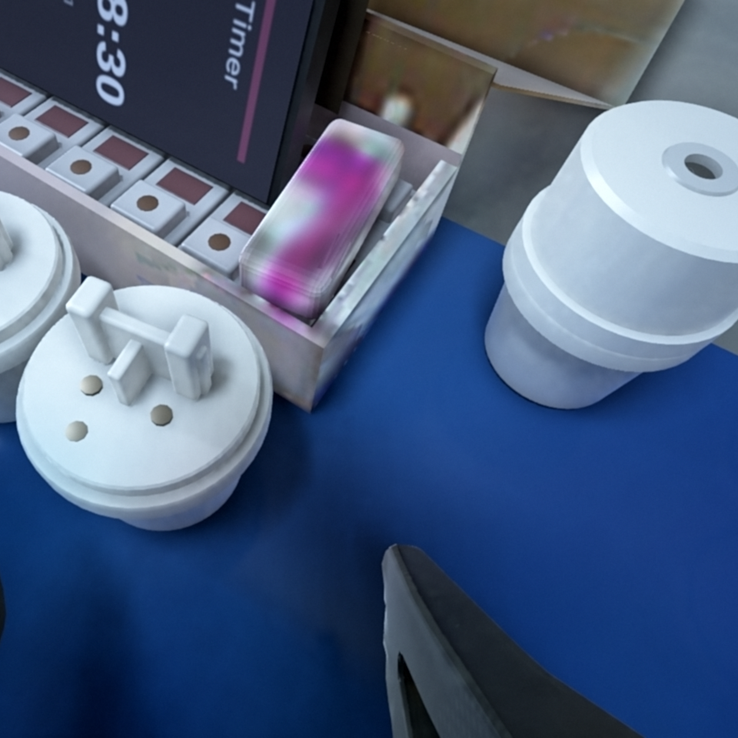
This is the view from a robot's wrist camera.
For a straight-on approach to the white cup at 663,261, shift the end effector 8.3cm to the right and 4.2cm up.
The gripper's remaining advance to be level with the white cup at 663,261 is 3.5cm.
Moving straight along its axis, the tool tip reaches the level of pixel 390,440 after 6.3cm.
Laterally, pixel 390,440 lies away from the gripper tips by 4.2cm to the right.
